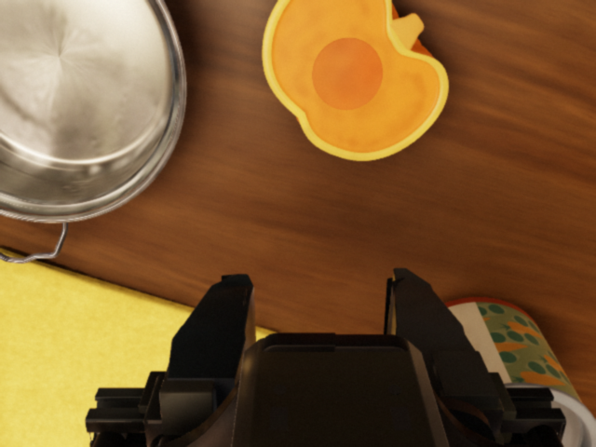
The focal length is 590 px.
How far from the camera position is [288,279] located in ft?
0.797

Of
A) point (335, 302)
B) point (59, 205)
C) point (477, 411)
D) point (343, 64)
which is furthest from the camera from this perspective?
point (335, 302)

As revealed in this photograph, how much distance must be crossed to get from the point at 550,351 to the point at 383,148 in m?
0.108

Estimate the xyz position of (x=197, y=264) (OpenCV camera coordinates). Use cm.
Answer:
(-4.1, 1.7, 24.1)

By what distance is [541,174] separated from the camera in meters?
0.221

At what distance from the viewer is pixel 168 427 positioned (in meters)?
0.117

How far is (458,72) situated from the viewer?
0.673ft

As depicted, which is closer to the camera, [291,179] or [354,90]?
[354,90]

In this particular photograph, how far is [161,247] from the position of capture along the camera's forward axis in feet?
0.778

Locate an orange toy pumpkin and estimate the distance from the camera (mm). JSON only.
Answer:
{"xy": [328, 73], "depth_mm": 178}

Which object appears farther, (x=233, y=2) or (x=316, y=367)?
(x=233, y=2)

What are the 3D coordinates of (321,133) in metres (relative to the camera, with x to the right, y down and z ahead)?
(0.007, -0.028, 0.186)

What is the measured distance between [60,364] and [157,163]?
11.7cm

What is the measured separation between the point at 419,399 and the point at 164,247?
0.171 meters

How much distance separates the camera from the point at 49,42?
20.2cm

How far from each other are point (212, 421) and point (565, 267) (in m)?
0.186

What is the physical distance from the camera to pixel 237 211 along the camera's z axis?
9.05 inches

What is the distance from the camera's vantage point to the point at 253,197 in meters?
0.227
